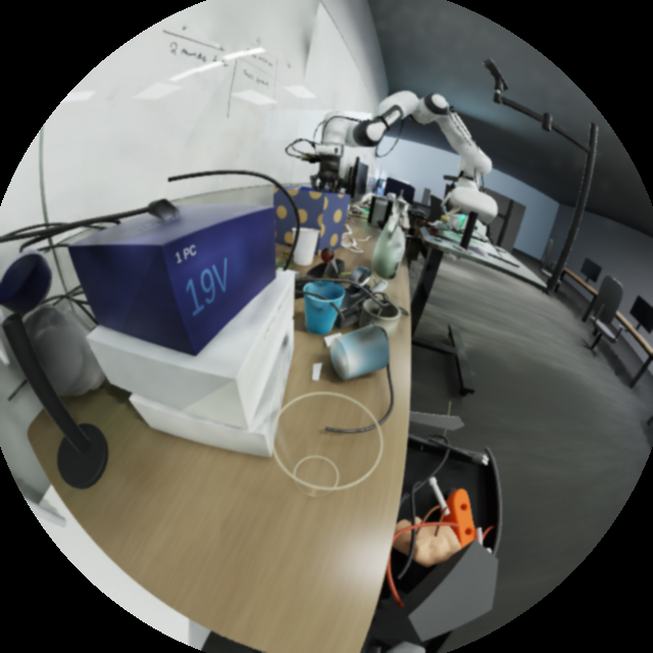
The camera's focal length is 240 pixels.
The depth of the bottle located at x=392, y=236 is 69.3 centimetres.
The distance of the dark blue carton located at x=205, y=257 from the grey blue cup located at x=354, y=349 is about 24.5 centimetres.
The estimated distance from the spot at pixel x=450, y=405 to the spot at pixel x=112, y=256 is 135.4 centimetres.
